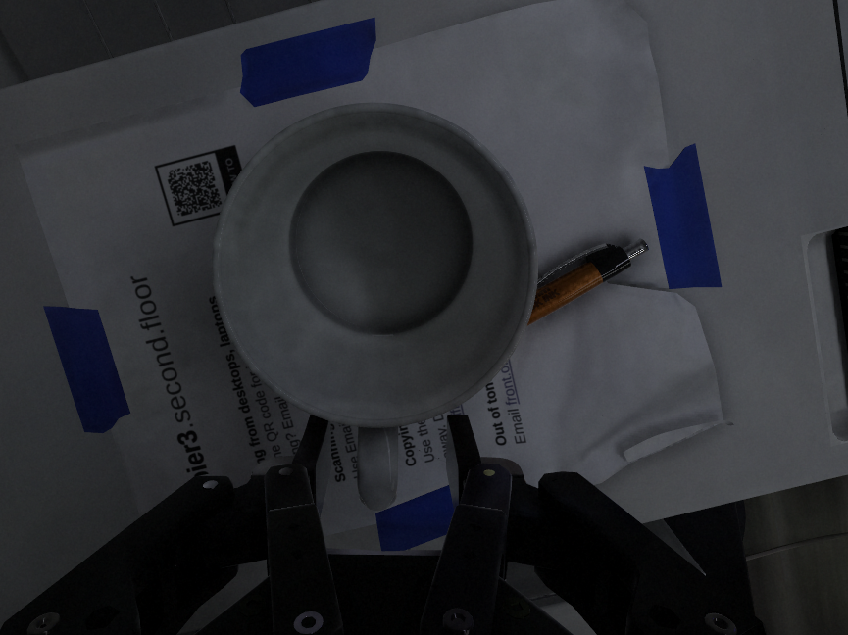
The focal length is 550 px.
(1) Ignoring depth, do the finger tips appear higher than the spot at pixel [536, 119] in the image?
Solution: no
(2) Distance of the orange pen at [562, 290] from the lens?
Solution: roughly 23.9 centimetres
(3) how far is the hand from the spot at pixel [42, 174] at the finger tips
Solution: roughly 19.2 centimetres
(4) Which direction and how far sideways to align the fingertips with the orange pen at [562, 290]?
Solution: right 7.5 centimetres
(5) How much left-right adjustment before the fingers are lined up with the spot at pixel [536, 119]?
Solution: right 6.4 centimetres
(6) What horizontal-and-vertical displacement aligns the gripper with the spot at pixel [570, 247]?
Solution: right 8.2 centimetres / up 6.2 centimetres
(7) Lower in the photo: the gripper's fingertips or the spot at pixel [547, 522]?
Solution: the spot at pixel [547, 522]
